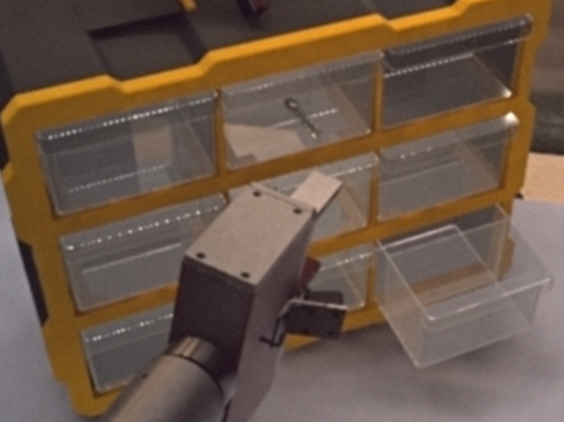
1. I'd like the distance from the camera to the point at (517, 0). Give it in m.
0.764 m
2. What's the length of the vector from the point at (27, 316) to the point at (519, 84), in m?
0.474 m
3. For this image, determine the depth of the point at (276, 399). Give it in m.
0.888 m
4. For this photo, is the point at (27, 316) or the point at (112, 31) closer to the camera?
The point at (112, 31)
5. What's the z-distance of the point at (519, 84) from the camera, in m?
0.821 m
